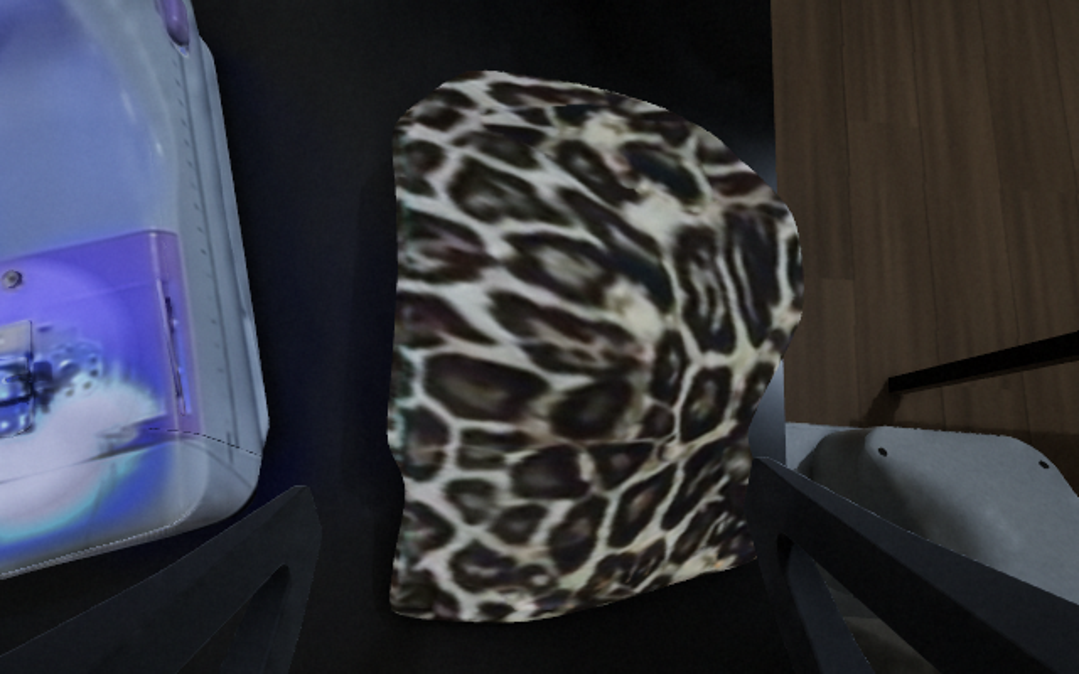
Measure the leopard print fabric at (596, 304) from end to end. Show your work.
Physical size ≈ 22.0 cm
Edge pixels: (591, 607), (600, 89)
Size in pixels = √((600 - 591)² + (607 - 89)²) = 518 px
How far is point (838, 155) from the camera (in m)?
1.12
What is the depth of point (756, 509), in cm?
10.9
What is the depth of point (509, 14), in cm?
31.5
